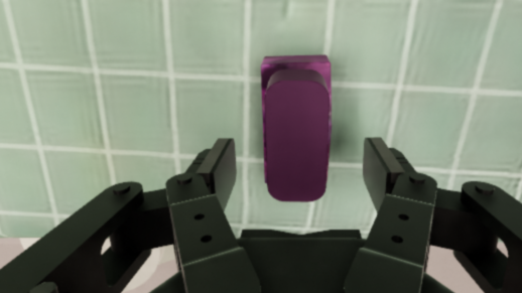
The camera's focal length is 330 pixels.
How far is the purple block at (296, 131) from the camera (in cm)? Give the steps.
True span ≈ 6.7 cm
Edges: (296, 55), (296, 202)
Span in pixels = 202 − 55 = 147 px
Depth = focal length × true span ÷ span in pixels = 330 × 6.7 ÷ 147 = 15.0 cm
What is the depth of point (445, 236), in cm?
10.2
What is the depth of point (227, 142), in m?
0.144
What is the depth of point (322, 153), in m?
0.141
